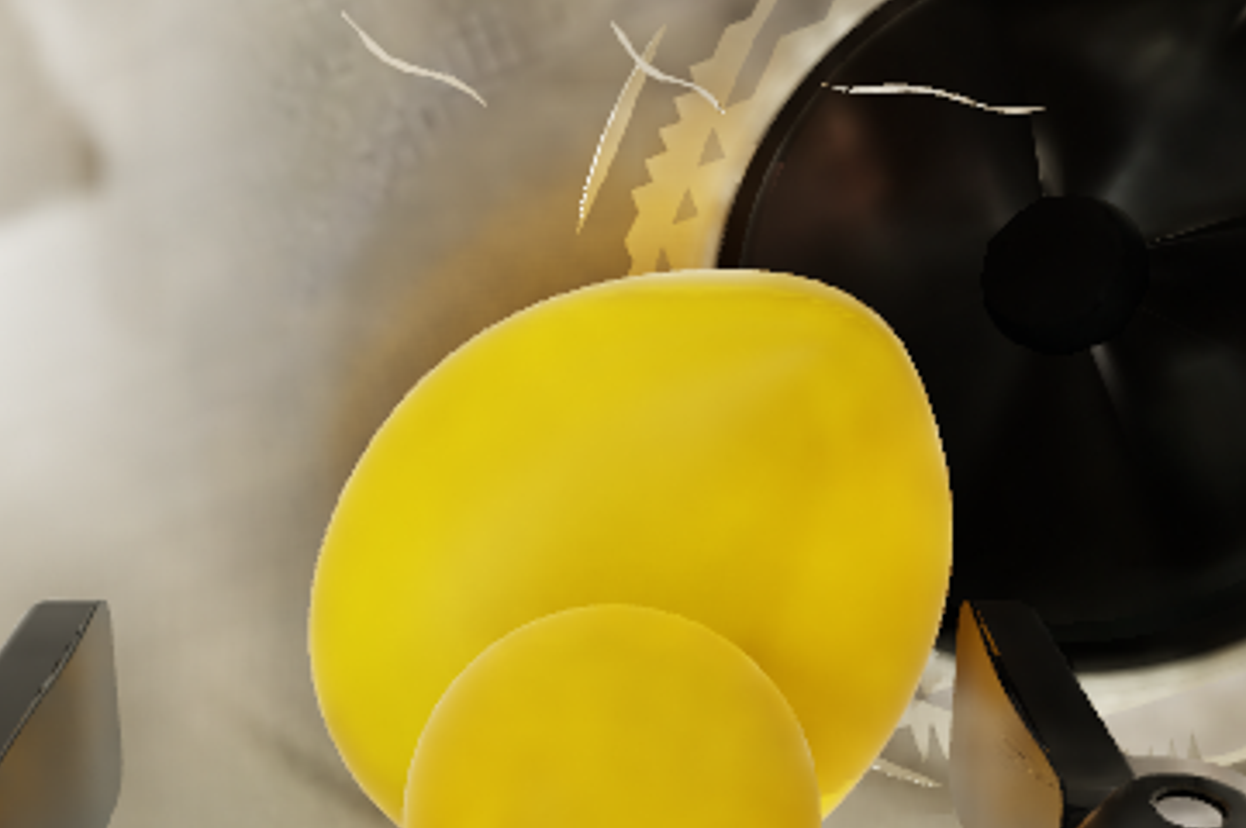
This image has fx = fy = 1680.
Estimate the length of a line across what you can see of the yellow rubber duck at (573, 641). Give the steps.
True span: about 6.3 cm
Edge pixels: (310, 641), (935, 641)
Span in pixels = 935 - 310 = 625 px
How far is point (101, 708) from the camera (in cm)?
16.1
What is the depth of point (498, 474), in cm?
15.9
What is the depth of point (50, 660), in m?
0.149
